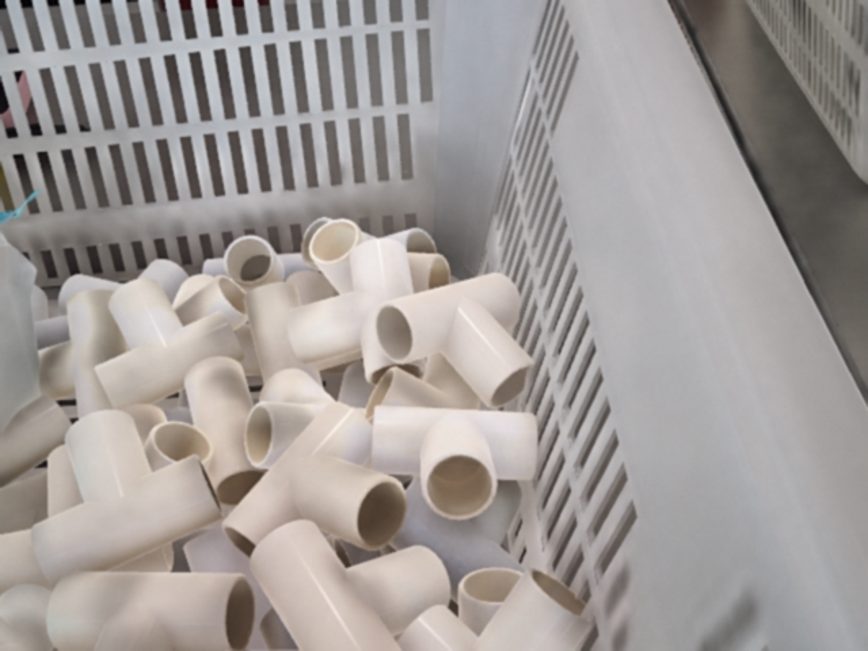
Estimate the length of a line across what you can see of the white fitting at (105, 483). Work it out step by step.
True span ≈ 4.0 cm
Edges: (77, 420), (139, 555)
Apparent span = √((139 − 77)² + (555 − 420)²) = 149 px
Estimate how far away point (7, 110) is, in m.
0.471
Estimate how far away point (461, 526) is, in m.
0.244
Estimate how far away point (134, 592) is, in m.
0.217
